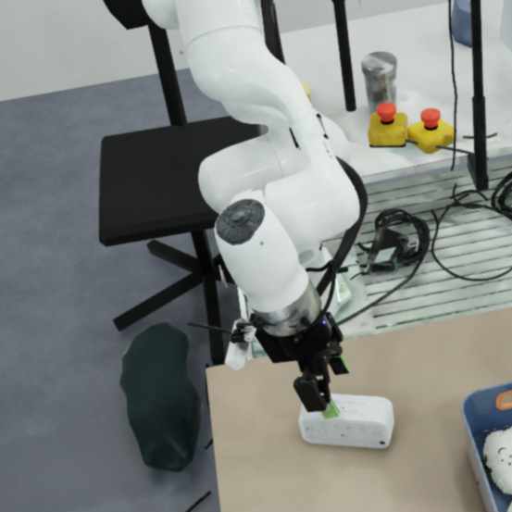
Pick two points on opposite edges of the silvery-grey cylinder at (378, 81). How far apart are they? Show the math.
True span ≈ 6.4 cm
Edges: (364, 84), (396, 79)
Span in the image = √((396 − 364)² + (84 − 79)²) = 32 px
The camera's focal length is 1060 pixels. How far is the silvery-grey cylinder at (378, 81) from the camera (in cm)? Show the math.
Distance = focal length × true span ÷ span in the image = 1060 × 6.4 ÷ 32 = 212.0 cm
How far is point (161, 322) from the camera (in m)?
3.115
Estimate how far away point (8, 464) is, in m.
2.774
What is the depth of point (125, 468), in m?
2.730
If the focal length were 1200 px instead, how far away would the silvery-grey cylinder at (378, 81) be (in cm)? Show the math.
Distance = focal length × true span ÷ span in the image = 1200 × 6.4 ÷ 32 = 240.0 cm
